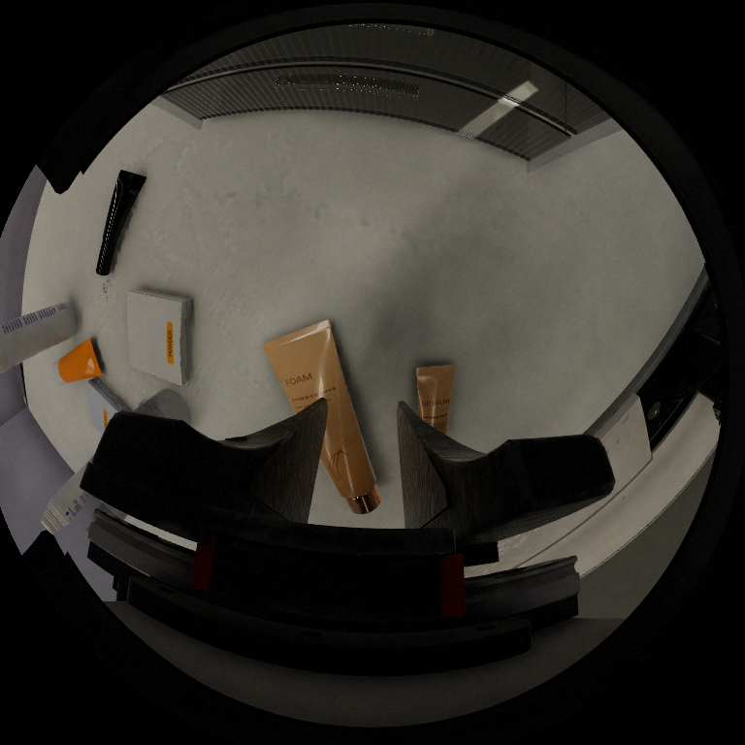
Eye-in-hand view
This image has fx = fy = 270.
Looking at the white bottle seen at column 69, row 319 and the beige cosmetic tube seen at column 309, row 377, the one closer to the robot's fingers is the beige cosmetic tube.
Looking at the black makeup tube seen at column 121, row 196 and the white flat box seen at column 152, row 340, the one closer to the robot's fingers is the white flat box.
Looking at the spot at column 110, row 405 and the orange tube seen at column 69, row 367, the one closer to the robot's fingers is the spot at column 110, row 405.
The approach-axis offset between the TCP and the spot at column 309, row 372 is 32 millimetres.
From the end effector fingertips to the spot at column 325, row 385 it is 45 millimetres.
The arm's lateral step to align the jaws with the spot at column 309, row 372 is 37 millimetres left.
